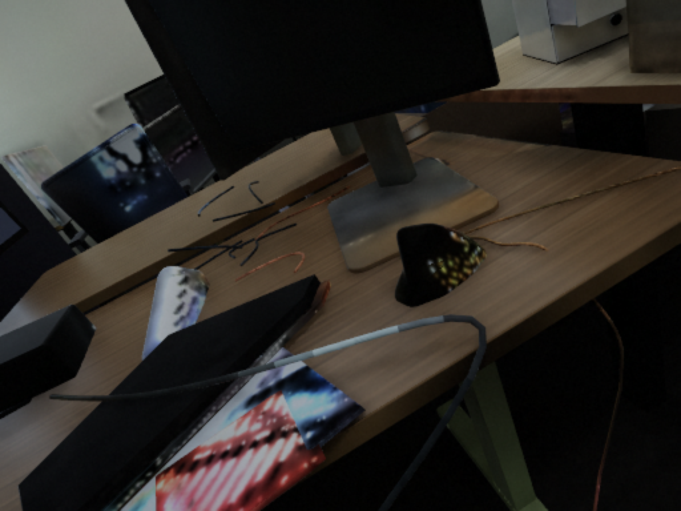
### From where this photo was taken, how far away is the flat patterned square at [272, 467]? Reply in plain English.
Approximately 322mm.

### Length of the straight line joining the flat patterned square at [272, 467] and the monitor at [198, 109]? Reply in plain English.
I'd say 658mm.

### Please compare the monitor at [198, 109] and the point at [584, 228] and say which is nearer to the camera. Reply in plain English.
It looks like the point at [584, 228] is nearer.

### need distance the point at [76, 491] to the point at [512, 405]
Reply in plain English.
They're about 1031mm apart.

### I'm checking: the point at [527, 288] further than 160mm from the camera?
yes

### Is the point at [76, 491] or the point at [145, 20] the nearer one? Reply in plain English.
The point at [76, 491], I think.

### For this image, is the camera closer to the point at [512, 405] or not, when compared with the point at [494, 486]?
no

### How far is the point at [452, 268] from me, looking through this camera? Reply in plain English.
Depth: 435mm.

